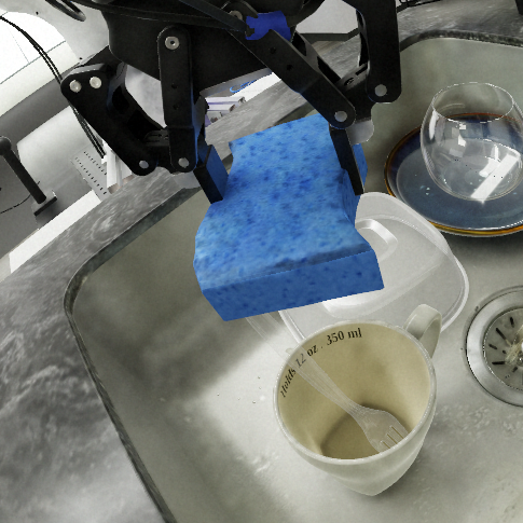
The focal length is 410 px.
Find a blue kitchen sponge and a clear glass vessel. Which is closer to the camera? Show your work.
Blue kitchen sponge: pixel (273, 215), depth: about 17.4 cm
Clear glass vessel: pixel (465, 163), depth: about 34.2 cm
Comparison: 17.4 < 34.2
Closer to the camera: blue kitchen sponge
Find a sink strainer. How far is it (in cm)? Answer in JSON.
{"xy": [512, 356], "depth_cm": 29.5}
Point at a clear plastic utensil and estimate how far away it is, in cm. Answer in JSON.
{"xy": [270, 331], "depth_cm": 23.4}
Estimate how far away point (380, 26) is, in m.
0.127
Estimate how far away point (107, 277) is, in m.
0.361
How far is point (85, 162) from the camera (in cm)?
85.9
